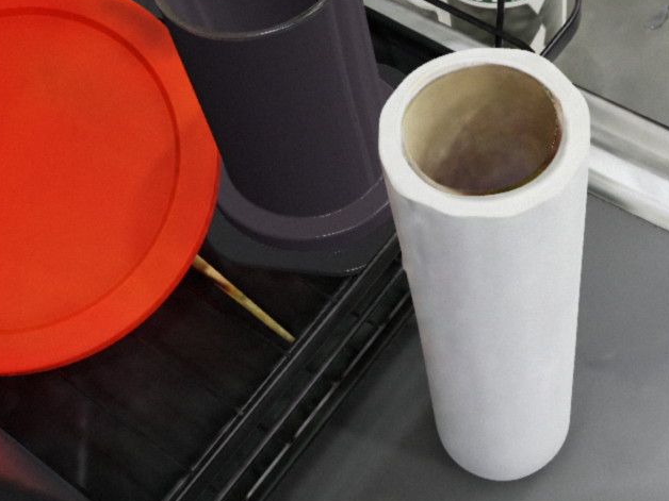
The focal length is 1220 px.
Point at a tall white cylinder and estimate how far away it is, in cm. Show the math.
Position in the image: (505, 303)
Edges: (402, 264), (581, 264)
Apparent size = 581 - 402 = 179 px
Physical size ≈ 5.0 cm
Distance = focal length × physical size / apparent size = 1220 × 5.0 / 179 = 34.1 cm
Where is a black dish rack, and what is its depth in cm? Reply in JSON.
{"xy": [213, 461], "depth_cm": 34.6}
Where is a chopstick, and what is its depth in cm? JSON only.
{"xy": [207, 267], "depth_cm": 48.1}
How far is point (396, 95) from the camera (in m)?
0.31
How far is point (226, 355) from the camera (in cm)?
48.2
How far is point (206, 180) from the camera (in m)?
0.46
